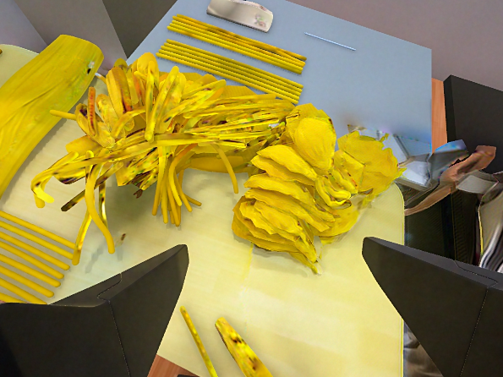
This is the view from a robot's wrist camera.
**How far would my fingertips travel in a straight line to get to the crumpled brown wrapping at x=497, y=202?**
I estimate 38.4 cm.

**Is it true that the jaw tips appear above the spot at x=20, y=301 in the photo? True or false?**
True.

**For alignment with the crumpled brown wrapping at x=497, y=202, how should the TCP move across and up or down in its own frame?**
It's 33.3 cm to the right and 3.0 cm down in the gripper's frame.

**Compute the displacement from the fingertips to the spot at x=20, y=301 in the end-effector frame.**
27.9 cm to the left, 12.6 cm down and 11.0 cm forward.

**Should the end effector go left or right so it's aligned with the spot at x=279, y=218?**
Going by the photo, right.

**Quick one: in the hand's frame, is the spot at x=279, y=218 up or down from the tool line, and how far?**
The TCP, moving up or down in the gripper frame to center on the spot at x=279, y=218, needs to go 4.0 cm down.

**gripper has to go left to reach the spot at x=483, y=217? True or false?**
False

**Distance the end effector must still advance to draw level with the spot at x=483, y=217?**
Looks like 17.9 cm.

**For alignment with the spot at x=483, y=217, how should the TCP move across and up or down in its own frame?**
Aligning the claw with the spot at x=483, y=217 in the end effector's frame takes 30.8 cm to the right and 4.8 cm down.

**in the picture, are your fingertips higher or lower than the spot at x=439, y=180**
In the picture, the fingertips appear lower than the spot at x=439, y=180.

